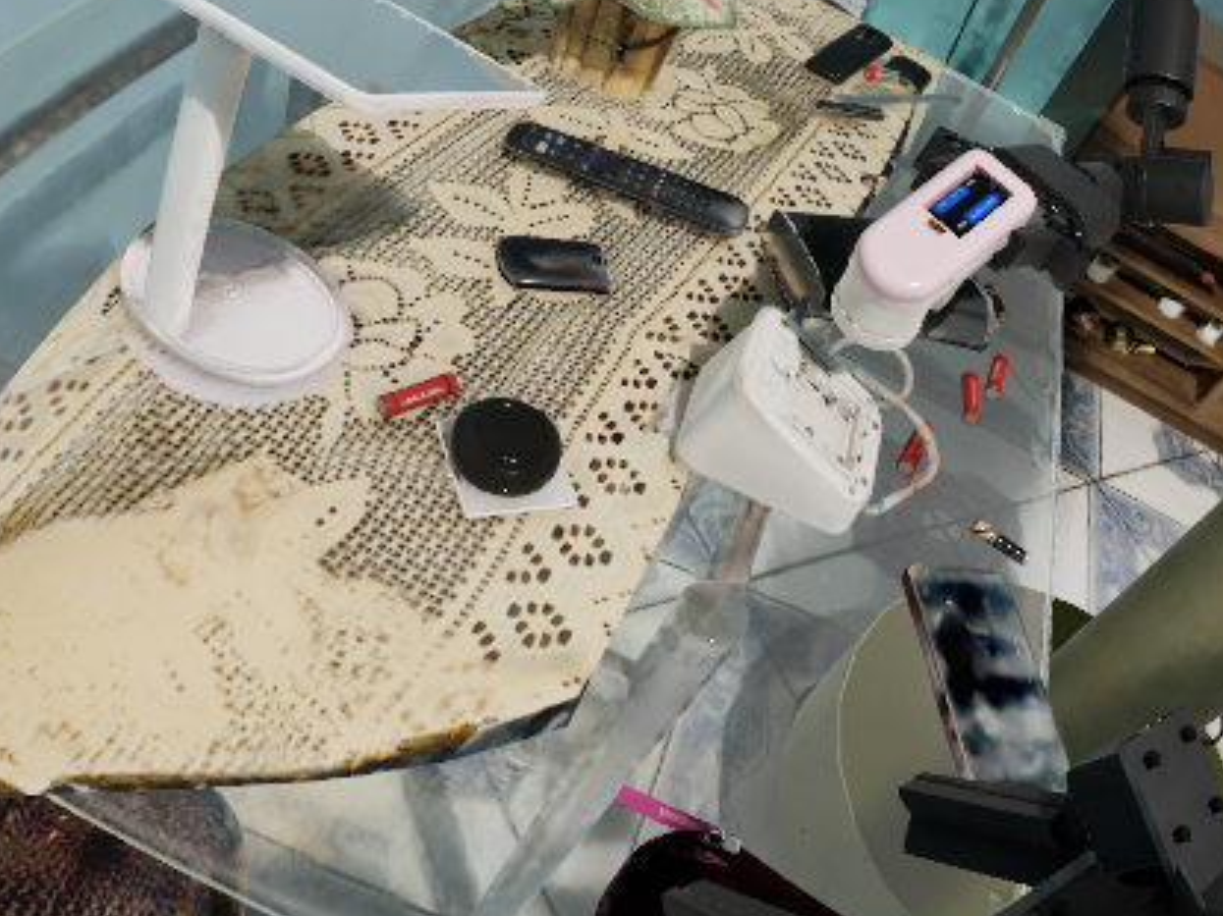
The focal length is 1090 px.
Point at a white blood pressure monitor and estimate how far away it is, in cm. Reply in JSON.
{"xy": [782, 434], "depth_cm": 61.6}
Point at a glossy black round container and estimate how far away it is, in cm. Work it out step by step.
Location: (487, 449)
Edges: (448, 447), (562, 447)
Span in pixels = 562 - 448 = 114 px
Real span ≈ 6.2 cm
Distance from the camera = focal length * real span / span in pixels = 1090 * 6.2 / 114 = 59.3 cm
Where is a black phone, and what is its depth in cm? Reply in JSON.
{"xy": [1003, 673], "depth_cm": 64.8}
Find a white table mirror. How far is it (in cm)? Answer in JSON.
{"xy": [366, 42], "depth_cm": 45.0}
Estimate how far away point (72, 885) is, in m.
0.621
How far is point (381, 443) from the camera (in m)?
0.574
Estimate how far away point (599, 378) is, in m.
0.671
